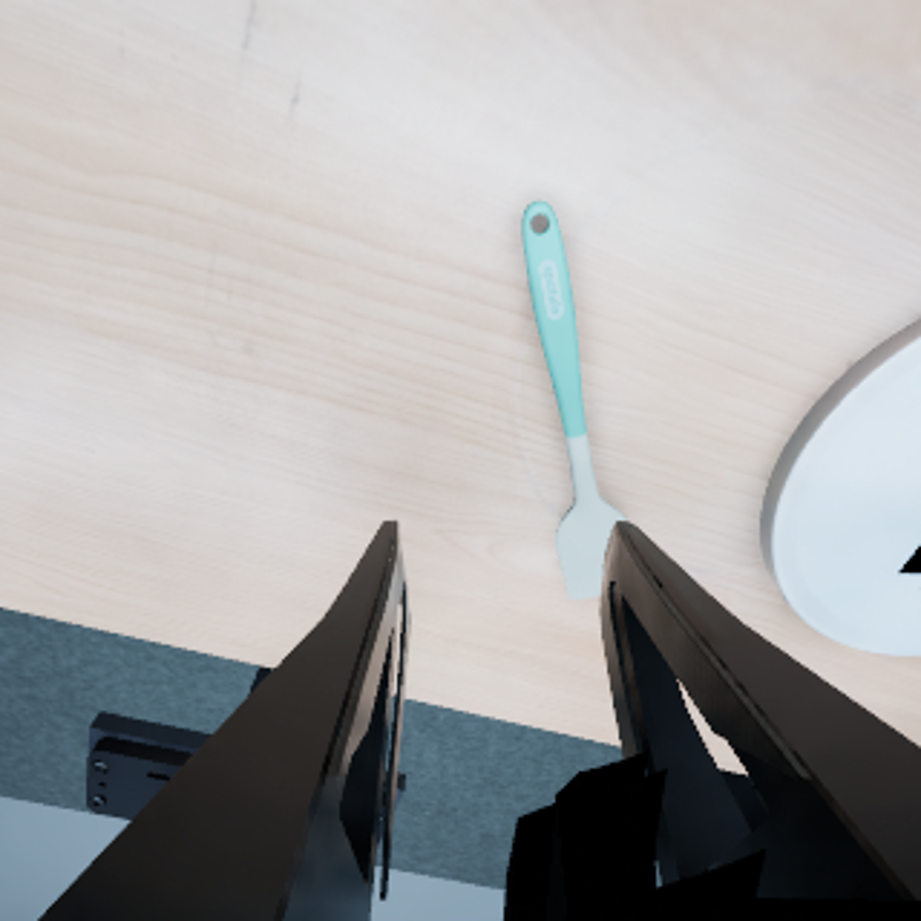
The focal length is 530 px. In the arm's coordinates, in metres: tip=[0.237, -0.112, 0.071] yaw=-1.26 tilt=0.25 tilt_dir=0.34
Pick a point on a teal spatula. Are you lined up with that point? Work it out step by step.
Teal spatula: at (577, 533)
Going straight down, the gripper lands at: (473, 360)
Gap right in the image ≈ 0.056 m
Gap up in the image ≈ -0.091 m
Image right, in the arm's axes = (cos(yaw), sin(yaw)) = (cos(-1.26), sin(-1.26)) = (0.306, -0.952)
Image up, in the arm's axes = (-sin(yaw), cos(yaw)) = (0.952, 0.306)
Move = gap right × image right + gap up × image up = 0.056 × (0.306, -0.952) + (-0.091) × (0.952, 0.306) = (-0.069, -0.081) m
New position = tip + move = (0.237, -0.112) + (-0.069, -0.081) = (0.168, -0.193) m
Length of the move = √((-0.069)² + (-0.081)²) = 0.106 m
Lined up (within 0.02 m)? 0.106 ≥ 0.02, so no
